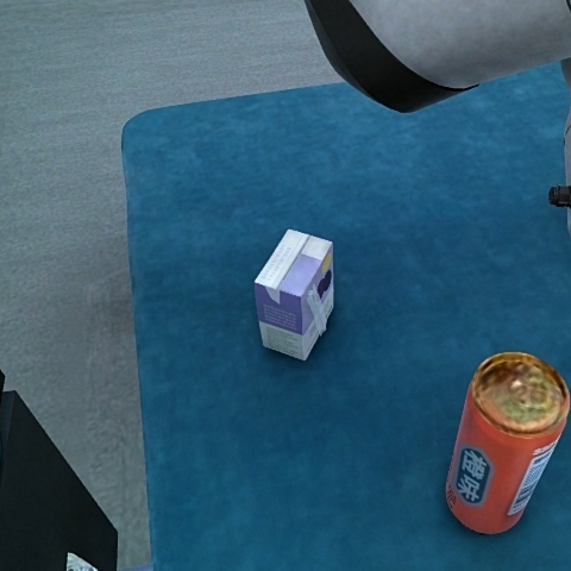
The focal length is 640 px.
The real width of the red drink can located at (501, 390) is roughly five centimetres.
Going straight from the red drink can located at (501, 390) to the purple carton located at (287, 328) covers twenty-one centimetres.
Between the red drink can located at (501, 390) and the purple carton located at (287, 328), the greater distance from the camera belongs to the purple carton.
